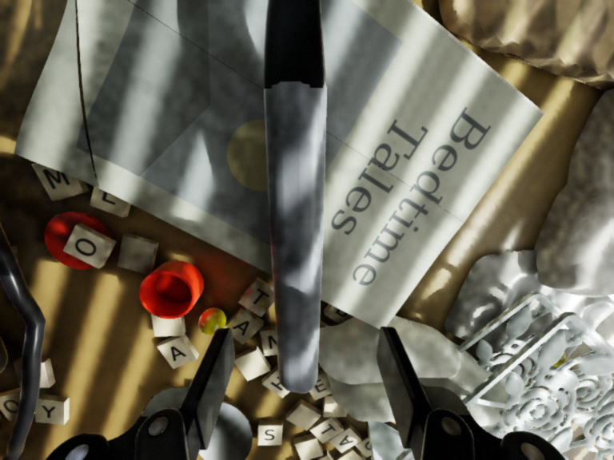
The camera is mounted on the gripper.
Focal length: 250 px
- sideways move to the blank tile @ (x=143, y=250): Left 3.7 inches
- forward gripper travel left to the letter tile @ (x=50, y=411): 0.5 inches
- axial distance tip to the blank tile @ (x=143, y=250): 1.2 inches
